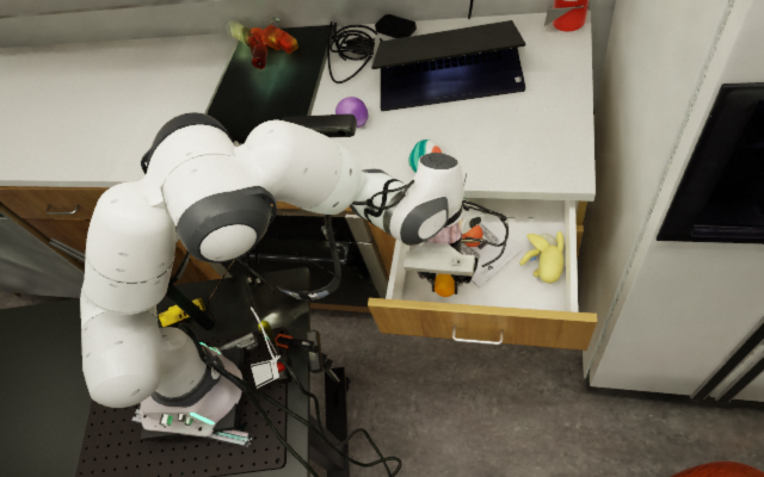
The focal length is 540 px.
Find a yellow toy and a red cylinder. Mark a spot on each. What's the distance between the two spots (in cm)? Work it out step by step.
Yellow toy: at (553, 261), depth ≈ 119.0 cm
Red cylinder: at (571, 10), depth ≈ 136.0 cm
Difference across the image ≈ 63.8 cm
Depth difference = 136.0 − 119.0 = 17.0 cm
Total distance = √(difference across the image² + depth difference²) = √(63.8² + 17.0²) = 66.0 cm
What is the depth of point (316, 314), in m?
2.11
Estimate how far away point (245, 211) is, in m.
0.64
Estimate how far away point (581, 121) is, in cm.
124.5
